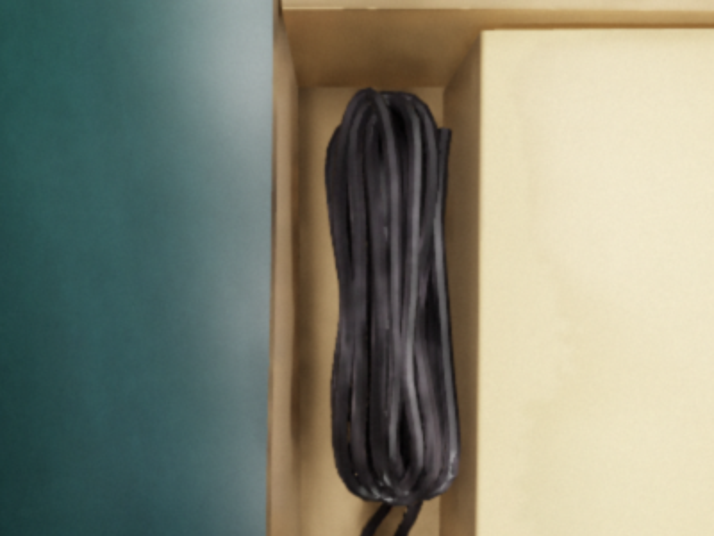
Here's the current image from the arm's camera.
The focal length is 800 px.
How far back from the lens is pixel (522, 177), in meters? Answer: Roughly 0.177 m.
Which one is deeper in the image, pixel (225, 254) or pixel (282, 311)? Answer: Pixel (225, 254).
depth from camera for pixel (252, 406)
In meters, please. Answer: Roughly 0.240 m.
